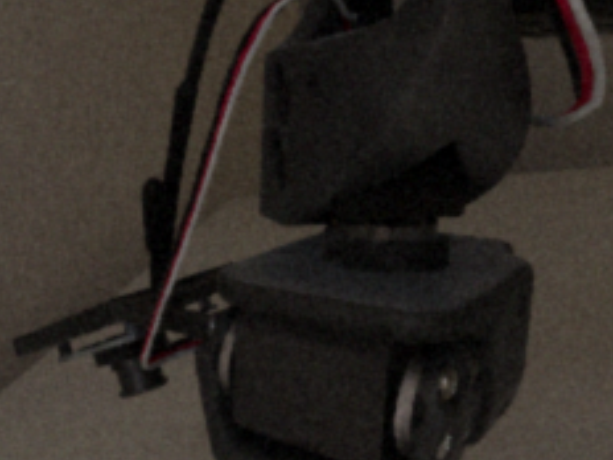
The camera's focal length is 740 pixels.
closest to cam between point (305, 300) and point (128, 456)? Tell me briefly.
Point (305, 300) is the nearer one.
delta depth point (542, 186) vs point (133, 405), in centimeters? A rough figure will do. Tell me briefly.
Around 59 cm deeper.
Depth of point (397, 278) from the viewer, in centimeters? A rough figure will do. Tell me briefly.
Roughly 14 cm.
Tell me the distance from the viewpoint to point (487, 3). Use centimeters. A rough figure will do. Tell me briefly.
Maybe 12 cm.
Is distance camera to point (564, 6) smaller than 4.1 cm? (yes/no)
No.
